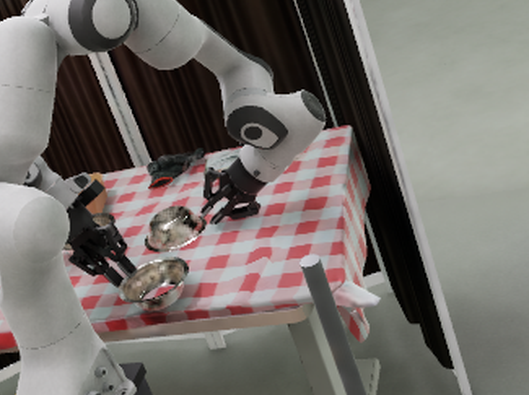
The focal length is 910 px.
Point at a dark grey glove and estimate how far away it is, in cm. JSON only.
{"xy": [163, 166], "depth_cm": 211.8}
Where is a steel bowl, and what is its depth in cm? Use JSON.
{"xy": [142, 280], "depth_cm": 168.6}
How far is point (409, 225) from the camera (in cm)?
194.3
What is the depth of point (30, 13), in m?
1.41
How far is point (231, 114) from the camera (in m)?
1.60
